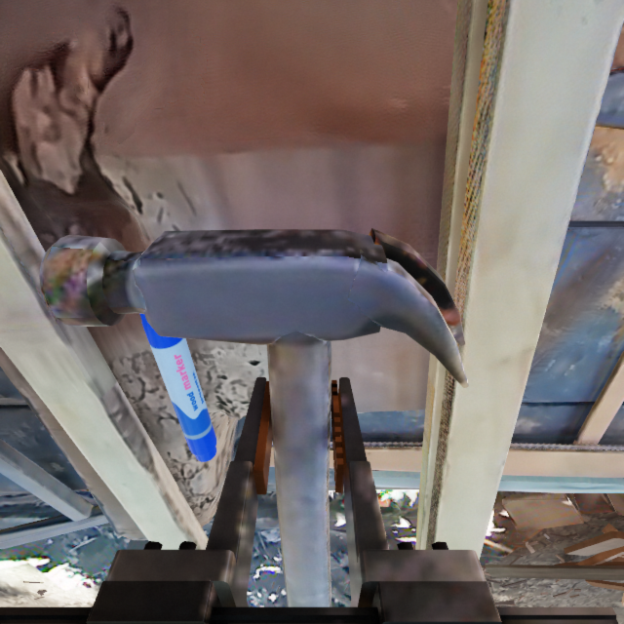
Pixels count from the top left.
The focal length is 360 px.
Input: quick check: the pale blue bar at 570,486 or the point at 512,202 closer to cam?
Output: The point at 512,202
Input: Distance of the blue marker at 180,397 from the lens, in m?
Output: 0.216 metres
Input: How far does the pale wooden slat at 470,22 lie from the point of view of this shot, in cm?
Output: 12.0 centimetres
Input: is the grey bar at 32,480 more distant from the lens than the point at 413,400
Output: Yes
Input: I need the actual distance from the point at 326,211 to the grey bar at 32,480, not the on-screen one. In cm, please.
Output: 58.6 centimetres
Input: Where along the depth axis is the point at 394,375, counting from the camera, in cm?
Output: 22.9 centimetres
